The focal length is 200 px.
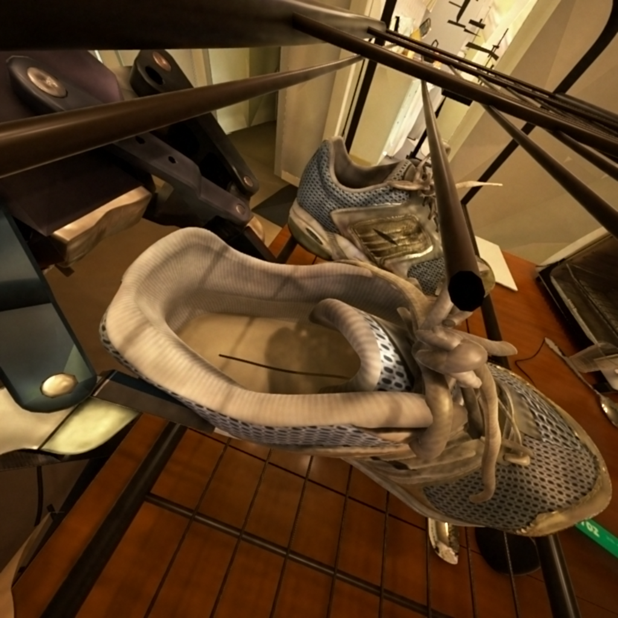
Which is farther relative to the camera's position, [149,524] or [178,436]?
[149,524]

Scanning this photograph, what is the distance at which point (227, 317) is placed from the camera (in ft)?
0.451

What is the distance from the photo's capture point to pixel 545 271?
1.881 feet

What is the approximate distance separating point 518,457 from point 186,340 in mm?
185

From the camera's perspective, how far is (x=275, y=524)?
0.225 metres

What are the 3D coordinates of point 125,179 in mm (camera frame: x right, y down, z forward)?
(-58, -41, 64)

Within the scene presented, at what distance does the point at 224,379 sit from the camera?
0.071 m

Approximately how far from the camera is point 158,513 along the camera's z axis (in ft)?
0.695

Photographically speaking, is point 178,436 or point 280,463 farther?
point 280,463

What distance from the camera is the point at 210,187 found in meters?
0.084

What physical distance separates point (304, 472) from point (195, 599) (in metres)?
0.137

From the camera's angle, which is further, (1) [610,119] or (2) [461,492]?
(1) [610,119]

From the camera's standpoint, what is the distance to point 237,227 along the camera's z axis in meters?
0.099

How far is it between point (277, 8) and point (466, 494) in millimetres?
219

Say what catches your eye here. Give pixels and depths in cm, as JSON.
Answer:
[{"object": "black metal rack", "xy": [37, 131], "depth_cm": 1.2}, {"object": "tan tablecloth", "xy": [6, 604], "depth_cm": 16.7}, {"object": "grey trainer", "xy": [232, 329], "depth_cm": 13.5}, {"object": "silver spoon", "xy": [613, 411], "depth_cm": 38.9}]

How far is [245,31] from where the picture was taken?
6.4 cm

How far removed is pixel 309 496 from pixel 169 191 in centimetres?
32.5

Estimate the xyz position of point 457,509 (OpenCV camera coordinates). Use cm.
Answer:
(7.4, 10.0, 10.0)
